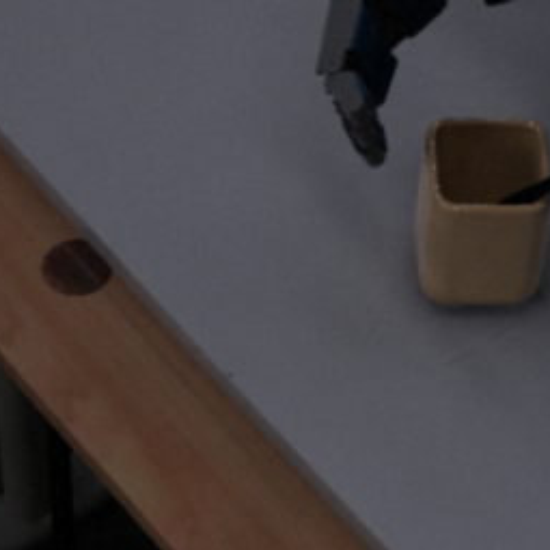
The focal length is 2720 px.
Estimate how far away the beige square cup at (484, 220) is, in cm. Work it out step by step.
Real size ~ 12.7 cm
Endpoints: (484, 119), (484, 304)
Size in the image = 304 - 119 = 185 px
Depth = focal length * real size / size in the image = 2720 * 12.7 / 185 = 186.7 cm
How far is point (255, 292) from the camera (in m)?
1.88
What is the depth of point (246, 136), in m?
1.96
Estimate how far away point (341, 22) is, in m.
1.73
